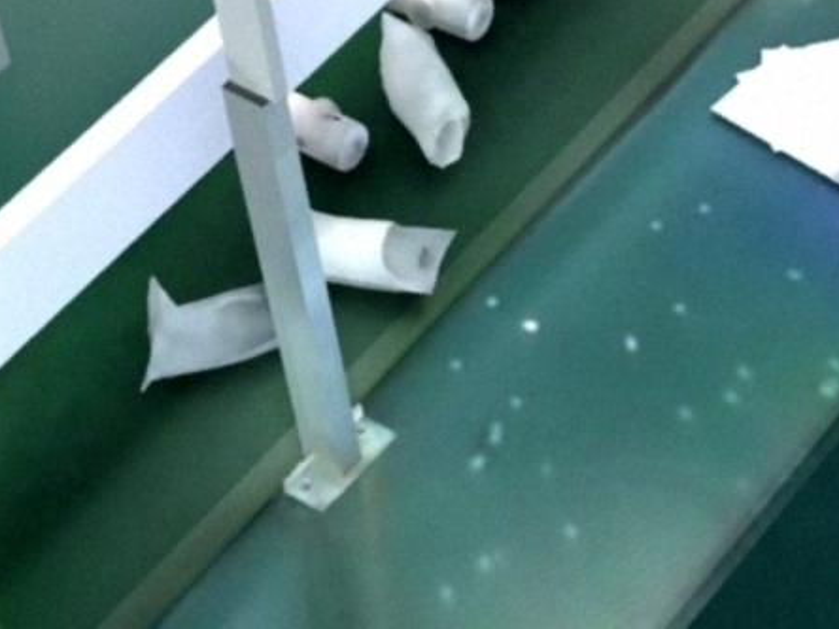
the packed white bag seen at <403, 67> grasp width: 0.06 m
